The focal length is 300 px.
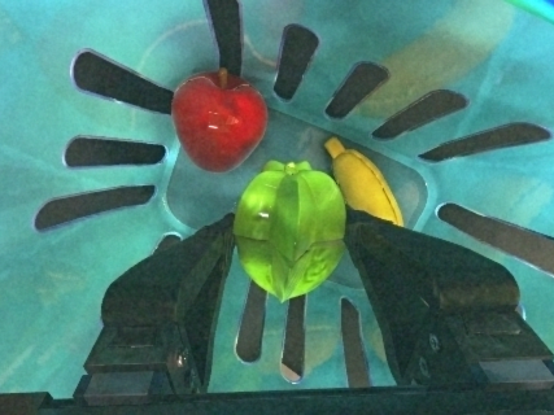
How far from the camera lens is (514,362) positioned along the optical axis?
6.9cm

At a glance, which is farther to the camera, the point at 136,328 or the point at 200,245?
the point at 200,245

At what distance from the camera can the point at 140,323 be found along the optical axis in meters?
0.078

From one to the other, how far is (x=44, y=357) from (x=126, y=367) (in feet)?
0.247

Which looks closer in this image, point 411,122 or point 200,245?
point 200,245

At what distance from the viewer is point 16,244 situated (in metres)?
0.117

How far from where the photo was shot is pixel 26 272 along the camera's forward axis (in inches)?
4.79

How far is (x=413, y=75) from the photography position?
120mm

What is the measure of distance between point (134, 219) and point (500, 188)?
20.8 cm

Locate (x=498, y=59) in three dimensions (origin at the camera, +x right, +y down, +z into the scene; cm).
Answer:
(6.6, -4.4, 9.3)

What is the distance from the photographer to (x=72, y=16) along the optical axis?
0.326 ft

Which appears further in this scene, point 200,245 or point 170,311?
point 200,245

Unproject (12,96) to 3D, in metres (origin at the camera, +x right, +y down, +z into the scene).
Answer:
(-0.083, -0.035, 0.093)

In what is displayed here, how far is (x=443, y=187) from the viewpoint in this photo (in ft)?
0.660

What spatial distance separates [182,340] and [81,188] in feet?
0.324

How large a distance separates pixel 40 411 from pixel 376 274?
11.1 centimetres

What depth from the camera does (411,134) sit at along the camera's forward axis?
6.72 inches

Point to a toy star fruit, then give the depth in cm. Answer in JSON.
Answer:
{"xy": [308, 201], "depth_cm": 12.1}
